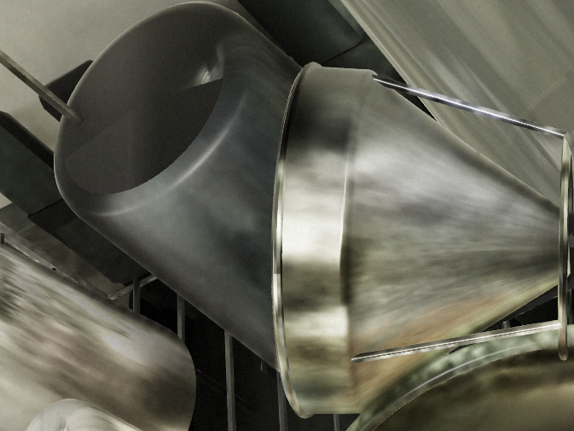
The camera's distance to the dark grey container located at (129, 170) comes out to 20 in.
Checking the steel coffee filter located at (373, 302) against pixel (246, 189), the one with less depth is the steel coffee filter located at (373, 302).
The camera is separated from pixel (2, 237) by 25 in.
